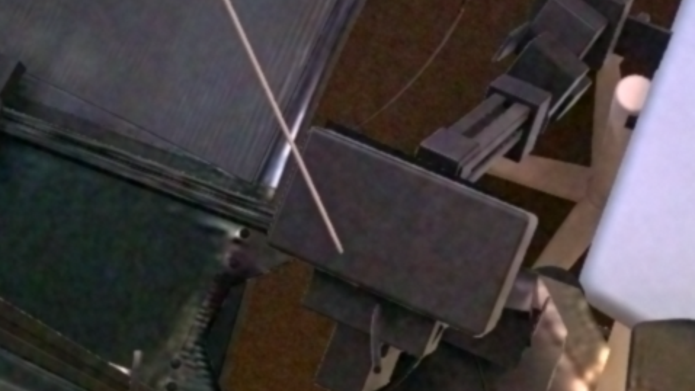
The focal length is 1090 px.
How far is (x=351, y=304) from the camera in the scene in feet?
1.471

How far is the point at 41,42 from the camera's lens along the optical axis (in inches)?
37.83

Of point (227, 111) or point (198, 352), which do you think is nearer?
point (198, 352)

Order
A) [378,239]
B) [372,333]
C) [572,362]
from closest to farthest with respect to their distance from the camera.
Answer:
1. [372,333]
2. [378,239]
3. [572,362]

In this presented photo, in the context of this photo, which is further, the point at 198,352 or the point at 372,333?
the point at 198,352

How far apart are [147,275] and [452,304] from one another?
19.31 inches

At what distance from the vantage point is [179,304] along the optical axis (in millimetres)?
864

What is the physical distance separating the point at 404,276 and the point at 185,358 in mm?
447

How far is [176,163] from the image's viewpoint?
2.974ft

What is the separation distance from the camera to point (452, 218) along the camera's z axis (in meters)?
0.429

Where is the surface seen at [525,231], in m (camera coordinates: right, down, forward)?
(0.070, 0.014, 0.424)

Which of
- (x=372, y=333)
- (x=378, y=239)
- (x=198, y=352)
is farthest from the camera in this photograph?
(x=198, y=352)

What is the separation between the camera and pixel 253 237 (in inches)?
34.34

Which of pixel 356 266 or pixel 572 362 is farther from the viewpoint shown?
pixel 572 362

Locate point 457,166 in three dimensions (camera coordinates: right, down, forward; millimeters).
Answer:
(49, -13, 481)

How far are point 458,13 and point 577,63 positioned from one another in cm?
57.4

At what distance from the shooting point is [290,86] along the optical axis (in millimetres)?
916

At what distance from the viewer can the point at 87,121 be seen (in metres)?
0.930

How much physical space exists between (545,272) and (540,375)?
0.424 ft

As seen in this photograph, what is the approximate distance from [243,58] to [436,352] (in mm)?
339

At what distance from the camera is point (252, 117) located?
911 mm

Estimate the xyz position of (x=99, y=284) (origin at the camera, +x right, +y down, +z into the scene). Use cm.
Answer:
(-19.4, 7.0, 87.9)

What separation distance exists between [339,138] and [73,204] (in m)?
0.512
